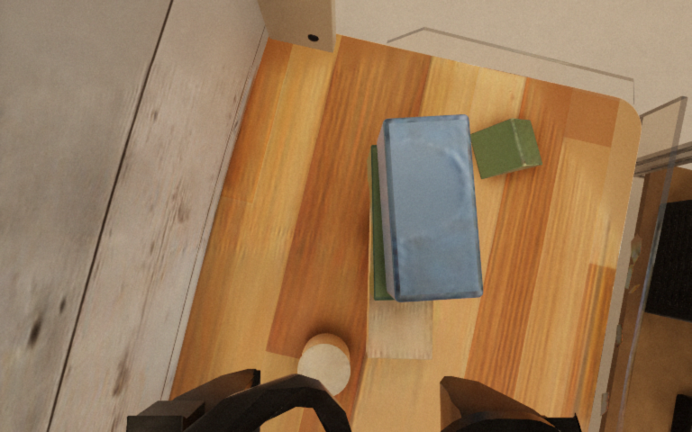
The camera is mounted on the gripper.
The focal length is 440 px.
**How far off is the green triangular block at (515, 139) from whoever took this picture? Give it in centimeters.**
25.7

**The blue block at (426, 207) is how far from the camera? Give it in centimeters.**
14.1

**What is the depth value of the spot at pixel (241, 330)? Give it in centimeters.**
26.7

